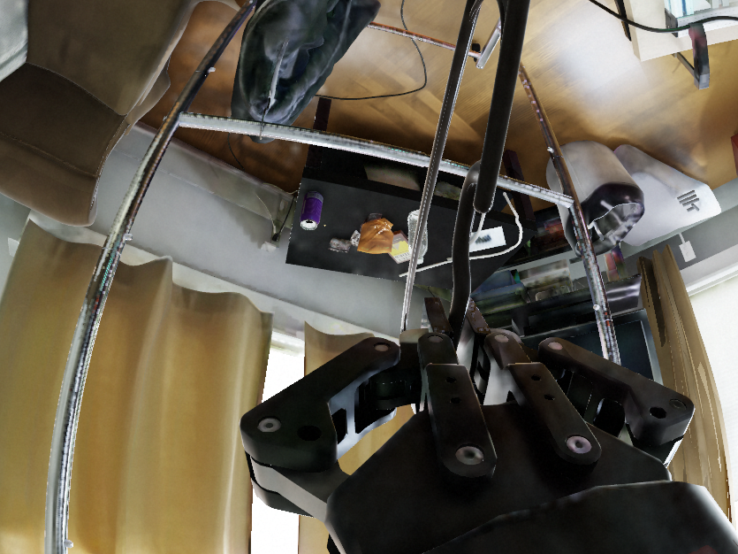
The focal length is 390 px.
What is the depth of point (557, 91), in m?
1.31
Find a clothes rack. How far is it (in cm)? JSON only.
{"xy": [97, 286], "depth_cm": 34.3}
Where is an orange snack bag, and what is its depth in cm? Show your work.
Pixel: (380, 242)
Edges: (373, 253), (379, 218)
Span in the image = sqrt((379 - 373)^2 + (253 - 218)^2) = 36 px
Physical span ≈ 12.6 cm
Distance = focal length * physical span / span in the image = 390 * 12.6 / 36 = 136.5 cm
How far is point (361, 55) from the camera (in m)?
1.23
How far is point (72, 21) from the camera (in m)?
0.58
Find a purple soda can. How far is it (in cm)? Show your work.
Pixel: (310, 221)
Edges: (308, 230), (314, 191)
Span in the image = sqrt((314 - 308)^2 + (230 - 191)^2) = 39 px
Physical span ≈ 13.0 cm
Distance = focal length * physical span / span in the image = 390 * 13.0 / 39 = 130.0 cm
